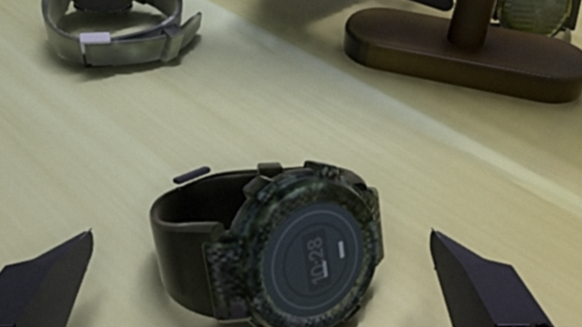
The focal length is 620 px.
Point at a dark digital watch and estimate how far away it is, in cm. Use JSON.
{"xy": [309, 224], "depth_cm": 17.7}
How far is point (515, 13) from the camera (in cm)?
33.9
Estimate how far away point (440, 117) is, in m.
0.291
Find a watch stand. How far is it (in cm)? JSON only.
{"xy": [382, 47], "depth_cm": 31.2}
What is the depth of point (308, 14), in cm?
36.8
